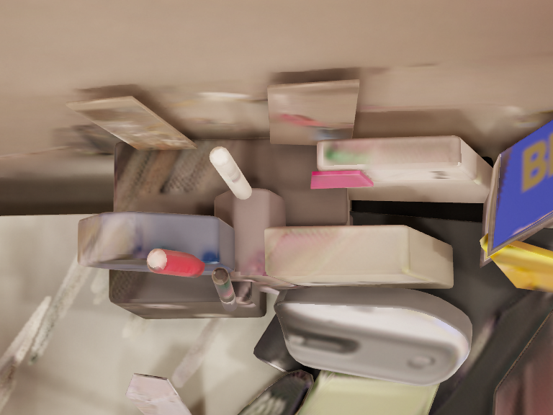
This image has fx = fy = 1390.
From where this photo was taken, how far away is the surface at 442,293?
A: 3556 mm B: 2057 mm C: 689 mm D: 1190 mm
Answer: C: 689 mm
Find the distance between the blue-grey pouch near 200,251 and the camera.
A: 577 mm B: 1008 mm C: 331 mm
Answer: A: 577 mm
How far is the blue-grey pouch near 200,251 to the cream box near 363,251?
A: 80 mm B: 56 mm
Answer: A: 80 mm
Distance of the surface at 519,407 from the lens?
A: 991 mm B: 666 mm
Answer: B: 666 mm
The surface at 394,408 — depth?
A: 669 mm B: 1055 mm
Answer: A: 669 mm
How much distance separates the camera from the cream box near 363,251?
A: 616 mm B: 297 mm C: 428 mm
Answer: A: 616 mm
